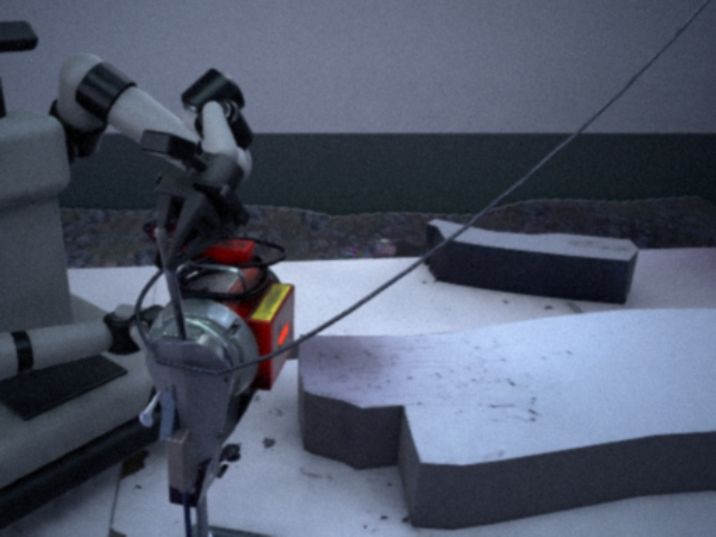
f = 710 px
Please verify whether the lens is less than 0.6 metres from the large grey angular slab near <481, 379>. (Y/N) N
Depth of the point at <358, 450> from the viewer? ~1.36 metres
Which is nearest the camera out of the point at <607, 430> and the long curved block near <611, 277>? The point at <607, 430>
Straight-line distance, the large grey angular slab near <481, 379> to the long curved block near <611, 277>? ~0.84 metres
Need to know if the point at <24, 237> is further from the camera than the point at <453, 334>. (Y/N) N
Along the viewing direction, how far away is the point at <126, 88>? ~1.18 metres
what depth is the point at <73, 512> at ~1.24 metres
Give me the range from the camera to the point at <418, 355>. ~1.50 metres
